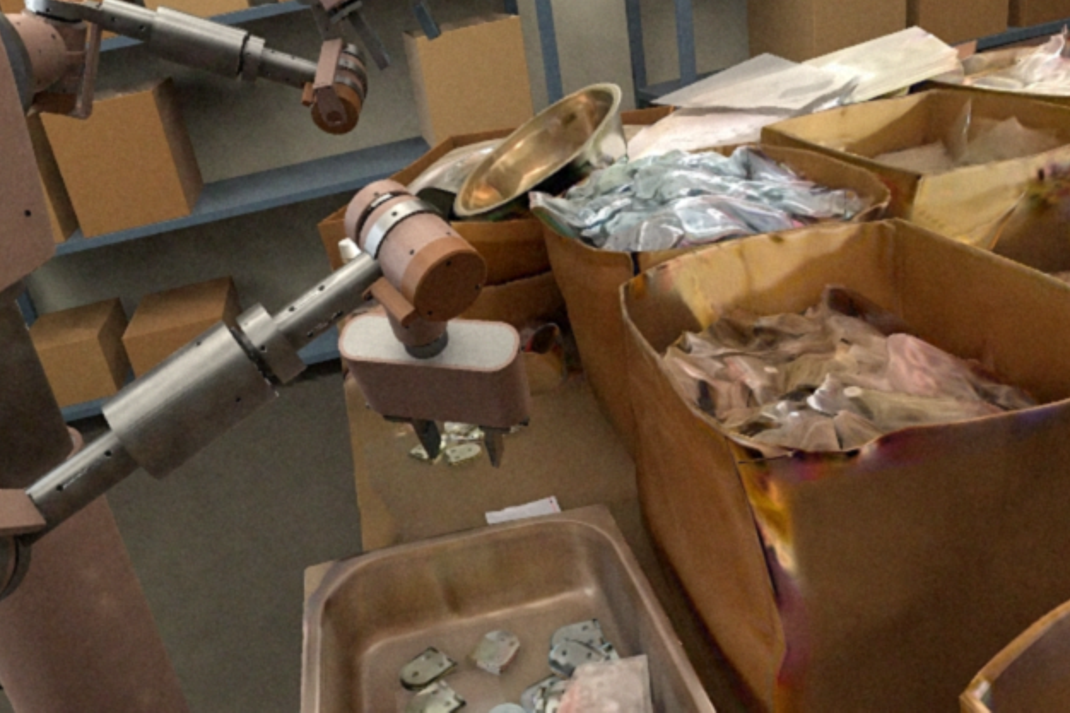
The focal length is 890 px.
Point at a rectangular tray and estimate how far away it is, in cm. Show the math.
Pixel: (438, 604)
Opposite edges: (304, 608), (663, 608)
Size in pixels = 663 - 304 = 359 px
True size ≈ 27.9 cm
Distance = focal length × true size / size in pixels = 890 × 27.9 / 359 = 69.2 cm
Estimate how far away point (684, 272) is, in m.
0.744
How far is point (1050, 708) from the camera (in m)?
0.404
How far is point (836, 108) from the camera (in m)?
1.098
